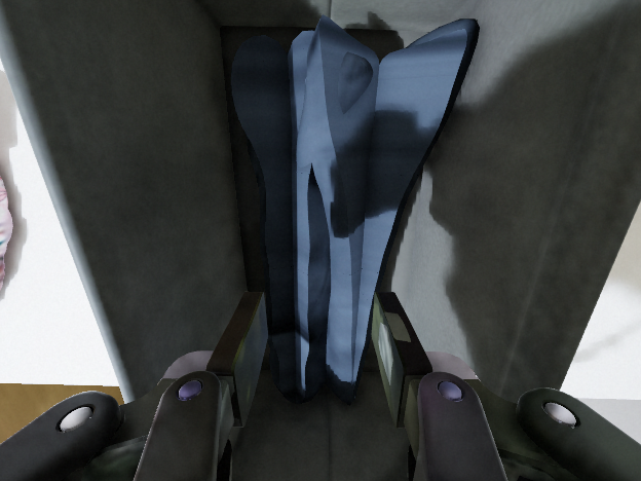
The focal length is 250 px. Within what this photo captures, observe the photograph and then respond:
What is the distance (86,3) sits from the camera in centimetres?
6.7

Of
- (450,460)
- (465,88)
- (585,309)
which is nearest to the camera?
(450,460)

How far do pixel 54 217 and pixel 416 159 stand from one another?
0.887 feet

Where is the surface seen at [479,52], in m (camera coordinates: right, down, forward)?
(0.073, -0.086, 0.117)

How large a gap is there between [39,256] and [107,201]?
0.222 meters

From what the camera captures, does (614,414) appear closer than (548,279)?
No

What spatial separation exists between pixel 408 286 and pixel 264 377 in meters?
0.157

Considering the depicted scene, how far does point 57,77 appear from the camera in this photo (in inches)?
2.36

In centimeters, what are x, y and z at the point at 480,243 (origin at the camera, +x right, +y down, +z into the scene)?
(7.3, 0.1, 11.7)

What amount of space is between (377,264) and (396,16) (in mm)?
139

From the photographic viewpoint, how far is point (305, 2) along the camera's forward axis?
129 millimetres

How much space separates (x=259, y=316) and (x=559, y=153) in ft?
0.356

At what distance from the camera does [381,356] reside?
8.8 centimetres

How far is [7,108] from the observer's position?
6.88 inches

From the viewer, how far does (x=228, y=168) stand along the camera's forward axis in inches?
6.80

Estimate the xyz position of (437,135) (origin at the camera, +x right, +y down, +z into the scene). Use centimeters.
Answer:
(6.0, -5.4, 13.1)

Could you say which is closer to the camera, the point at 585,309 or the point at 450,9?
the point at 585,309

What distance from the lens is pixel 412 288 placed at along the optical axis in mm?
204

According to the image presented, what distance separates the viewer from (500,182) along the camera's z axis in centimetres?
10.3

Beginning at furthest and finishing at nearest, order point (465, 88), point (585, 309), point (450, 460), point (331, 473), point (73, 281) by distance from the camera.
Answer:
point (73, 281)
point (331, 473)
point (465, 88)
point (585, 309)
point (450, 460)

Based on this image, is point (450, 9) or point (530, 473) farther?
point (450, 9)

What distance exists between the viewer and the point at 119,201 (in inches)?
3.14

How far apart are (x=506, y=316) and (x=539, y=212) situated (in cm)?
4.2
